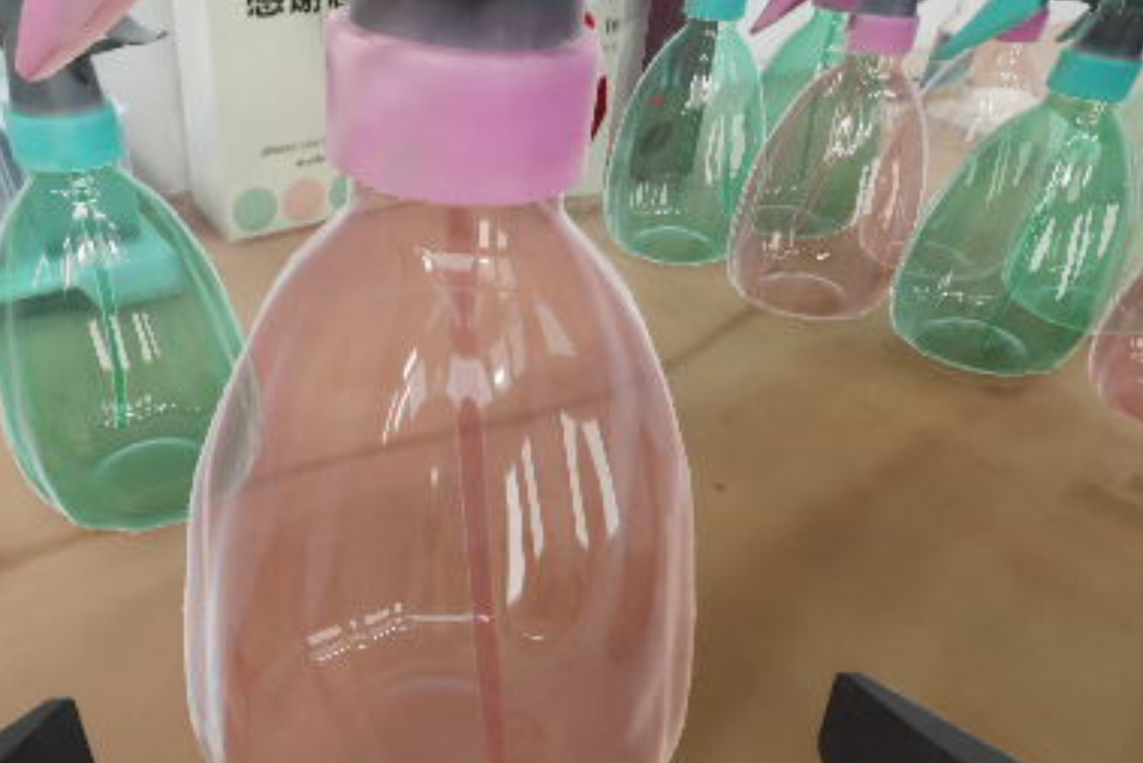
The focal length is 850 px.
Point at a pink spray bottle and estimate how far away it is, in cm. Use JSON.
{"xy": [342, 538], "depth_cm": 9.8}
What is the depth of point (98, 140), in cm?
24.6
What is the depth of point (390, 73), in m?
0.083
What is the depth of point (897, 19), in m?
0.370
